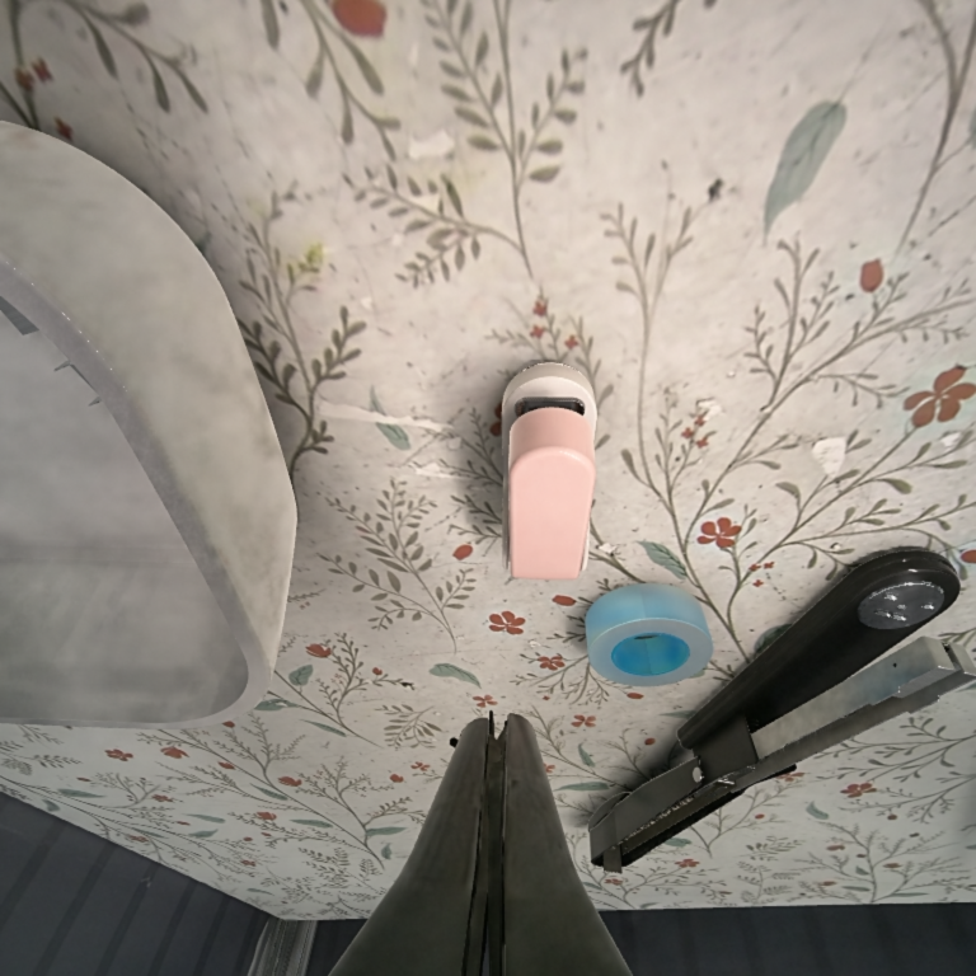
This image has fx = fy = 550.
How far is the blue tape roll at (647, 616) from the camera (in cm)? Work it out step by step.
Real size ~ 4.6 cm
Edges: (587, 640), (708, 629)
Size in the image = sqrt((708 - 587)**2 + (640 - 629)**2) = 121 px
Distance = focal length * real size / size in the image = 550 * 4.6 / 121 = 20.9 cm
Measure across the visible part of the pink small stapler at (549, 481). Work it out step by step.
Real size ~ 6.3 cm
Edges: (549, 362), (549, 579)
Size in the image = 579 - 362 = 217 px
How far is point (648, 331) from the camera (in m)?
0.151
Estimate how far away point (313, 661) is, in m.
0.271
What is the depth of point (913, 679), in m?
0.181
